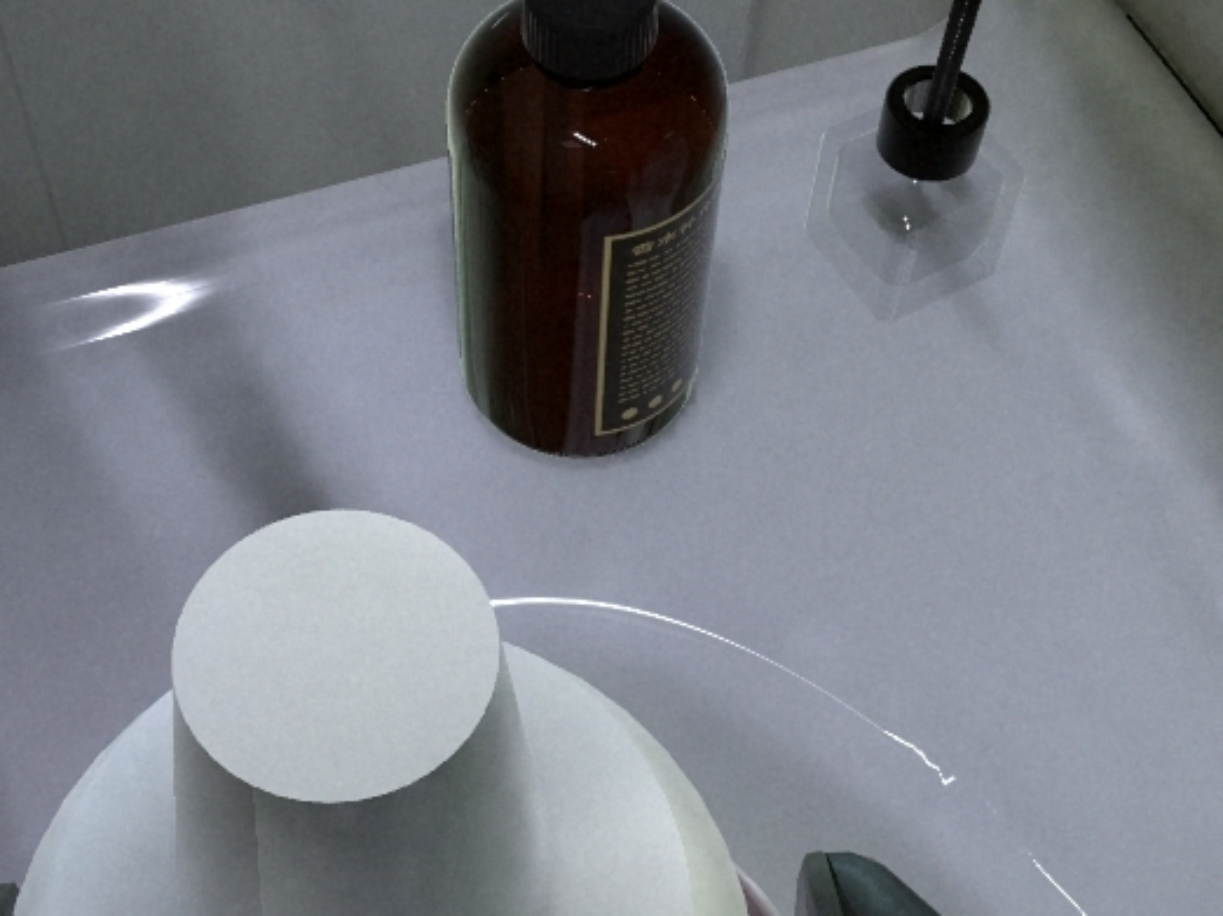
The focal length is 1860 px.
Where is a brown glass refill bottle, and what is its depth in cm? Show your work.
Location: (577, 310)
Opposite edges: (452, 227), (716, 227)
Apparent span = 716 - 452 = 264 px
True span ≈ 6.7 cm
Distance from the camera = focal length · true span / apparent span = 1860 · 6.7 / 264 = 47.2 cm
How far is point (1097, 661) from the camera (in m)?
0.490
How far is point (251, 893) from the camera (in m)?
0.047
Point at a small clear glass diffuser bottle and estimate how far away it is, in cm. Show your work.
Location: (935, 181)
Opposite edges: (829, 264), (993, 136)
Apparent span = √((993 - 829)² + (264 - 136)²) = 208 px
True span ≈ 6.2 cm
Distance from the camera = focal length · true span / apparent span = 1860 · 6.2 / 208 = 55.4 cm
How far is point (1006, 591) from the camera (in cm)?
50.4
